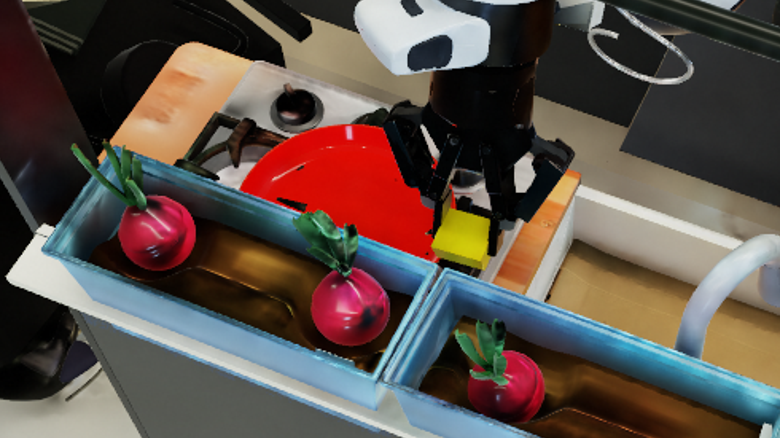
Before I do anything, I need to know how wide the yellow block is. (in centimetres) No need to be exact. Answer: 4
